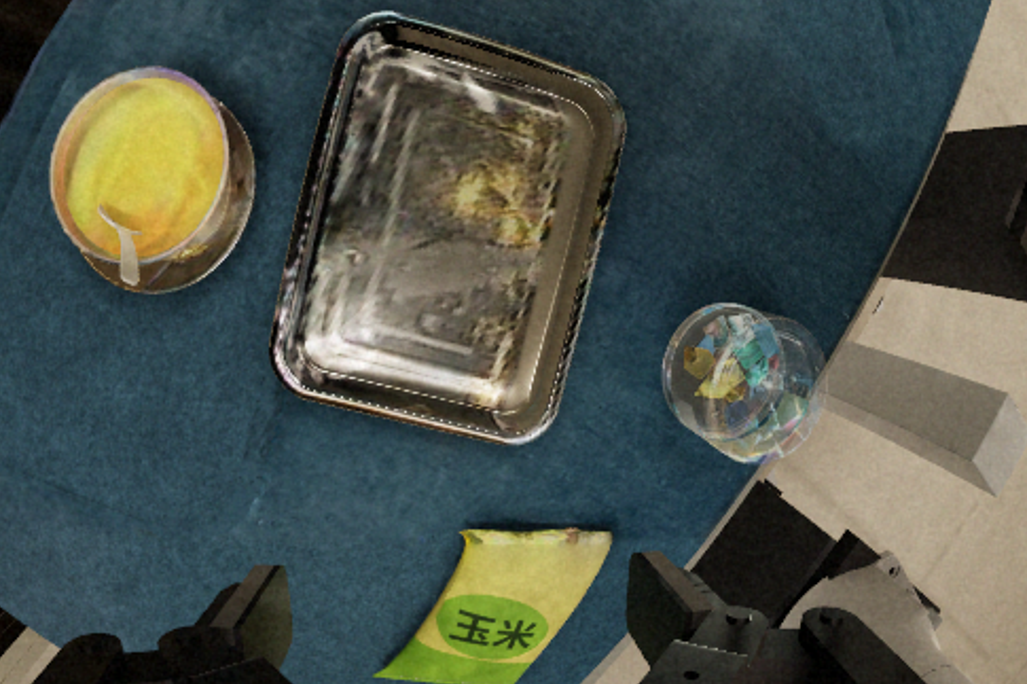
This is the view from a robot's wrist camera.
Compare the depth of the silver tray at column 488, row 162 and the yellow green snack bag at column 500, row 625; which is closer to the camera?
the silver tray

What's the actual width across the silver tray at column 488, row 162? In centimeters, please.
19.2 centimeters

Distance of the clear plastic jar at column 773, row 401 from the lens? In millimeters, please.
352 millimeters

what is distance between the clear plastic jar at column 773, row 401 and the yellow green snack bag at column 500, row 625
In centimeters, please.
24.8 centimeters

